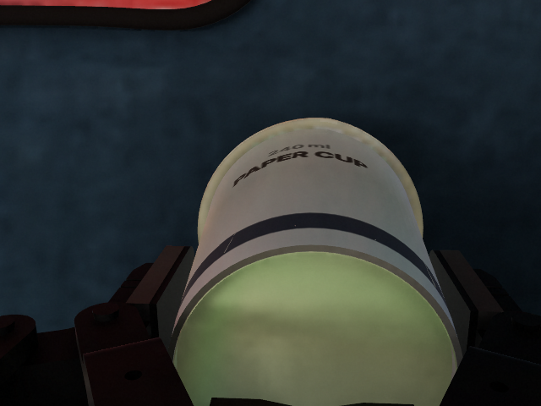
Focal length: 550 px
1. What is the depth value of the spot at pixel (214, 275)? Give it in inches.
approximately 4 in
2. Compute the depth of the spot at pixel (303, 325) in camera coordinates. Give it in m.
approximately 0.11 m
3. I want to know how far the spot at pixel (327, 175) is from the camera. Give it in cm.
approximately 13 cm
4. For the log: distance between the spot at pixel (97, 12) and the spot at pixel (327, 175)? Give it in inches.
approximately 5 in
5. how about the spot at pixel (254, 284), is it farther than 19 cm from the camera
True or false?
false
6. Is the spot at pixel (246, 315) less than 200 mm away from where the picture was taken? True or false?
true
